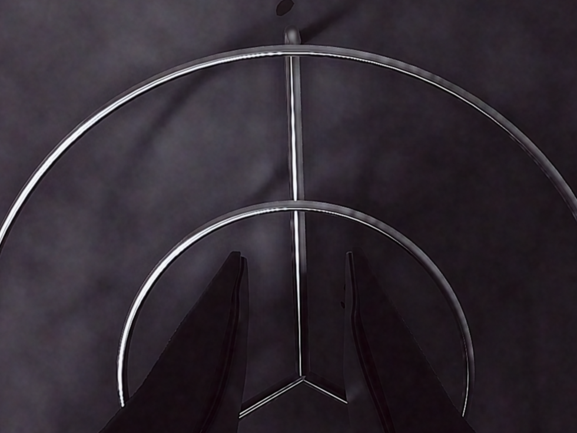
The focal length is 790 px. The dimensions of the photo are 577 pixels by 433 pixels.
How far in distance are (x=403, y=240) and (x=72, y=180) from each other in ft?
0.23

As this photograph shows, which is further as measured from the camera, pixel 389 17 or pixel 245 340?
pixel 389 17

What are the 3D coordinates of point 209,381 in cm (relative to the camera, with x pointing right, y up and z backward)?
(-1.1, -2.3, -11.1)

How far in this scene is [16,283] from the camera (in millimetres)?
165

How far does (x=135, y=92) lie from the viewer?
0.411 feet

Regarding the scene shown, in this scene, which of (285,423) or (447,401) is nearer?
(447,401)

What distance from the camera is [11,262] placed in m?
0.16

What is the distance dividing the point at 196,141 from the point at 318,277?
3.7 cm

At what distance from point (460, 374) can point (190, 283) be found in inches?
2.34

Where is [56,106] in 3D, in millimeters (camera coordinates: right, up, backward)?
(-46, 22, -159)

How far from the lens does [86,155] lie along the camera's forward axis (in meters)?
0.16

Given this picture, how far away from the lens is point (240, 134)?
15.9cm

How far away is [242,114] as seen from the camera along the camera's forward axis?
0.518ft

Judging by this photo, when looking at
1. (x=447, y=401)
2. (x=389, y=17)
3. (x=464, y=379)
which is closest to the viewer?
(x=447, y=401)

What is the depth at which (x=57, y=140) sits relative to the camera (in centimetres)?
16.0

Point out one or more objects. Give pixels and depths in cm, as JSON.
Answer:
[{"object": "wire steaming rack", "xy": [293, 83], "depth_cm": 12.6}]

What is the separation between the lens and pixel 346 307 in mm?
132

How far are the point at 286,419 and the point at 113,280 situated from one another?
0.05 meters
